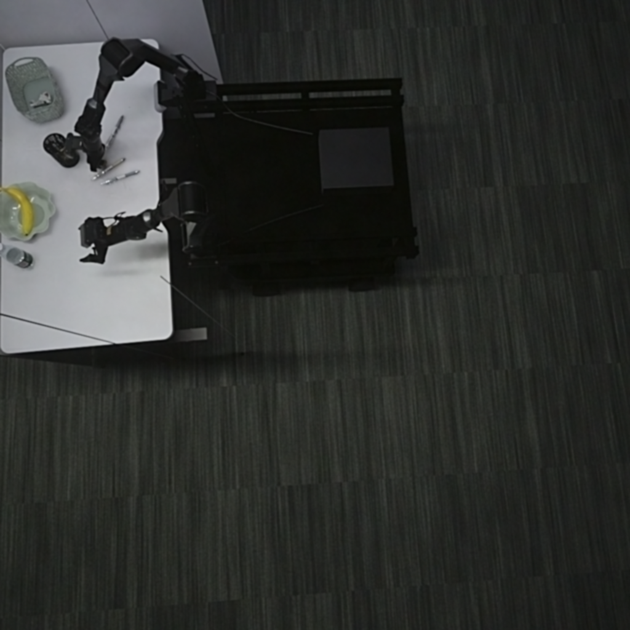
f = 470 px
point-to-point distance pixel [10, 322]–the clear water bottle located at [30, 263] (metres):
0.22
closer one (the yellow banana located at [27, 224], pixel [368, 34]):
yellow banana located at [27, 224]
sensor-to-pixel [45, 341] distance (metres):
1.64
